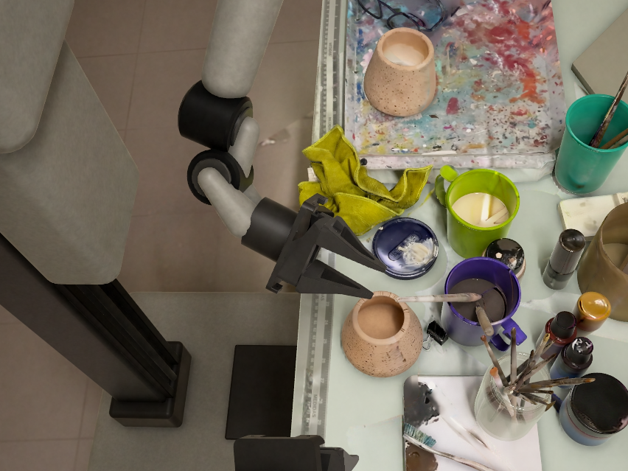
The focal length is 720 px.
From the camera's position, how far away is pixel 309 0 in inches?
90.62

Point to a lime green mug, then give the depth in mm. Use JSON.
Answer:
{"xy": [471, 206], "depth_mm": 926}

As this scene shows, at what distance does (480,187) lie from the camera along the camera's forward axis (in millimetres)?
924

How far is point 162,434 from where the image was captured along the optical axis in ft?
4.83

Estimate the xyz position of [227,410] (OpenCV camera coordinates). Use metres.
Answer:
(-0.177, 0.358, 1.483)

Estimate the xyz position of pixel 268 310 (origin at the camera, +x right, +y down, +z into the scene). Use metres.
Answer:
(-0.099, 0.165, 1.579)

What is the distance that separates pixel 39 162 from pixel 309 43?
1.66m

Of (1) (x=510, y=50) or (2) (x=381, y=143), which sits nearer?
(2) (x=381, y=143)

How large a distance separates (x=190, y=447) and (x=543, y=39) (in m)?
1.01

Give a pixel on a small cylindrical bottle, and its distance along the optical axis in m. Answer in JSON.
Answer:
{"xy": [558, 278], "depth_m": 0.877}

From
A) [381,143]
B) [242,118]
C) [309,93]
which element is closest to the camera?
[242,118]

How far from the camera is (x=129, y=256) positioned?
1915 mm

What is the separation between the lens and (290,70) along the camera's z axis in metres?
2.17

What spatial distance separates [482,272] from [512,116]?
0.938 ft

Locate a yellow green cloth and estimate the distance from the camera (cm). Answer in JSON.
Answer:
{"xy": [335, 177], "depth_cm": 97.3}

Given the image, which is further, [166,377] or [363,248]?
[166,377]

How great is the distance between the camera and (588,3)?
1.13m

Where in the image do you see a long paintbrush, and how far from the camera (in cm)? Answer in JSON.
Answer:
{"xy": [449, 297], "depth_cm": 79.7}

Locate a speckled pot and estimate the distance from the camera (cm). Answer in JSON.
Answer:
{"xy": [372, 335], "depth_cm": 89.2}

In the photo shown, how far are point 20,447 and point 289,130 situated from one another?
1.07m

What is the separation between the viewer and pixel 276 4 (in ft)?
2.26

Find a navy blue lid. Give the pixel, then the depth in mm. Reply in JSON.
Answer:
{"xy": [400, 244], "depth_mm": 948}

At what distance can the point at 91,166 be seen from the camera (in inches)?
30.16
